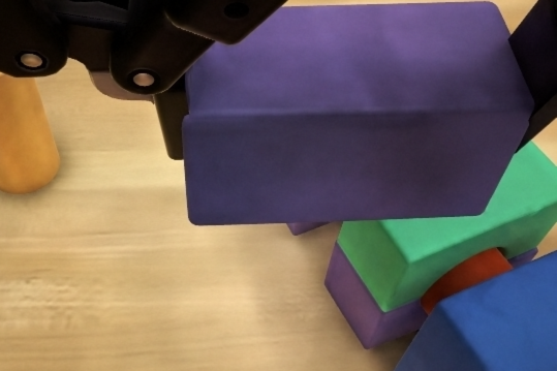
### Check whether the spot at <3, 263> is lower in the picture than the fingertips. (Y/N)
Y.

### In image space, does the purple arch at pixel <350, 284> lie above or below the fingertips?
Below.

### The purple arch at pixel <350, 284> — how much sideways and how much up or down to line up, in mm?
Right: 24 mm, down: 17 mm.

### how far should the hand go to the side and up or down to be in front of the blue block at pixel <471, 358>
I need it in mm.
Right: 48 mm, down: 54 mm.

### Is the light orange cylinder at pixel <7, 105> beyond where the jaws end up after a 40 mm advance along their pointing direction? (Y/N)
Y.

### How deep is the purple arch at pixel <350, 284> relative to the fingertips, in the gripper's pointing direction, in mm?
Approx. 106 mm.

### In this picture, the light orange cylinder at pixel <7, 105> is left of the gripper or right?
Left.

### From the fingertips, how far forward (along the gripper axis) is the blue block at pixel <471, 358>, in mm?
Approx. 45 mm.

